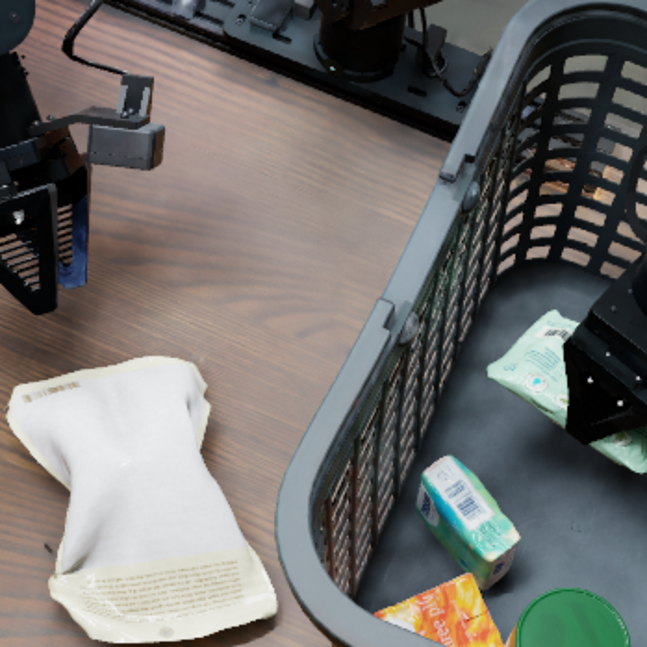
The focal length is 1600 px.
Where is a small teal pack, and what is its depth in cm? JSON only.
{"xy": [451, 488], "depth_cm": 98.7}
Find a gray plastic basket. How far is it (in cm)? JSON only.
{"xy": [577, 499], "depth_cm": 105.0}
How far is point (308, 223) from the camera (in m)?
1.162
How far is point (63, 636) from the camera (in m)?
0.988
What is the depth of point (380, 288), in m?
1.142
